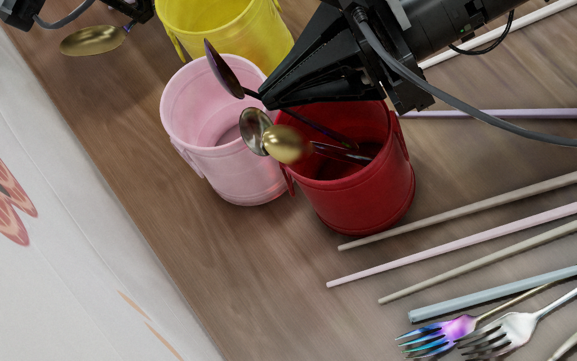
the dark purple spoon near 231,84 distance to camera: 0.738 metres.
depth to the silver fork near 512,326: 0.842 metres.
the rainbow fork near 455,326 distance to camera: 0.855 metres.
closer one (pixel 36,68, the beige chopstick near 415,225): The beige chopstick near 415,225.
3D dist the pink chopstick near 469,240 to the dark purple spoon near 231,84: 0.254 metres.
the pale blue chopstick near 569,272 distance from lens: 0.841 metres.
